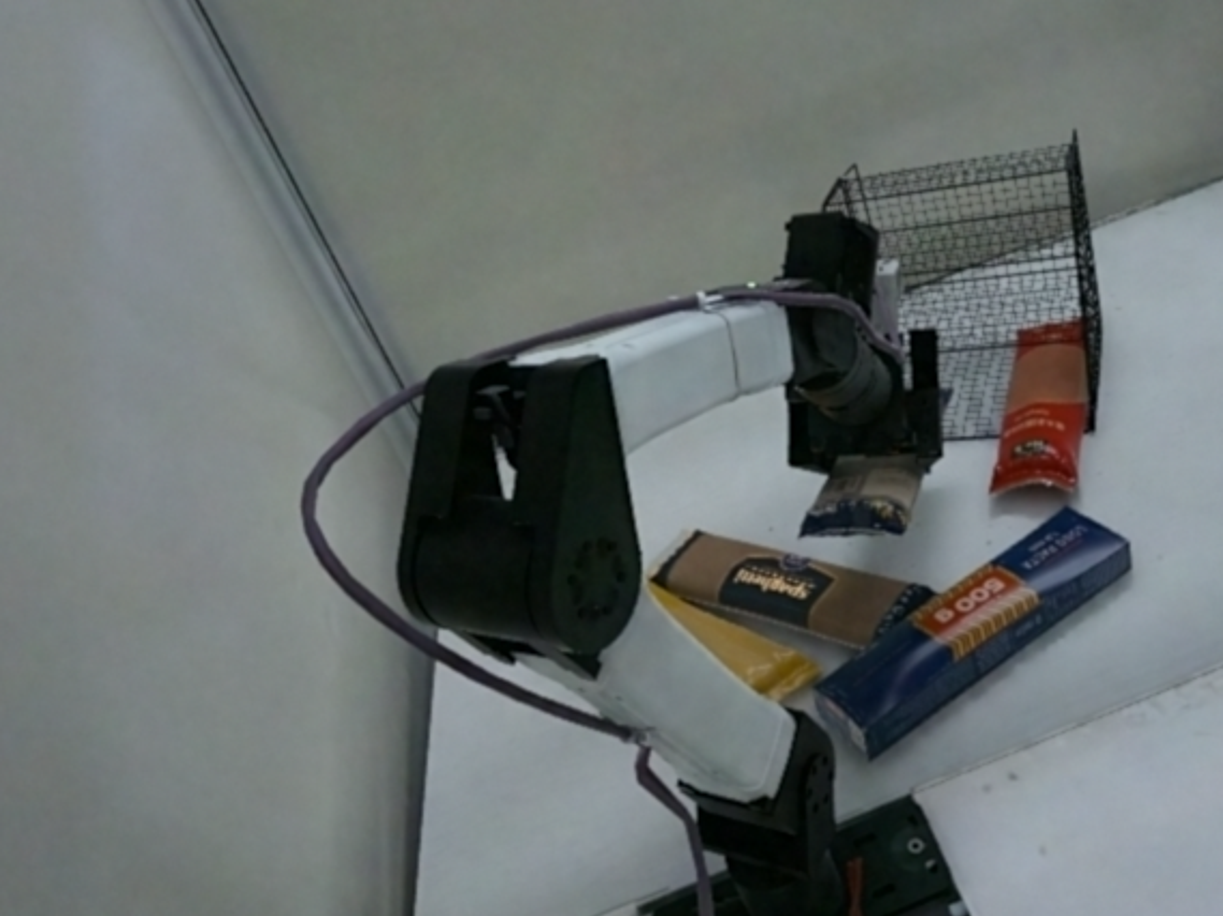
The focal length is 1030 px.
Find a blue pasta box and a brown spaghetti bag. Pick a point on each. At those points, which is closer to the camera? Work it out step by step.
Blue pasta box: at (923, 643), depth ≈ 79.0 cm
Brown spaghetti bag: at (734, 566), depth ≈ 94.7 cm
Comparison: 79.0 < 94.7
Closer to the camera: blue pasta box
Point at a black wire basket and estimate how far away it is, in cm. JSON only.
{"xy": [1097, 334], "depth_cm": 112.0}
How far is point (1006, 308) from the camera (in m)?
1.27
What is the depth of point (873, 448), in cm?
77.5
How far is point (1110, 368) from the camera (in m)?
1.10
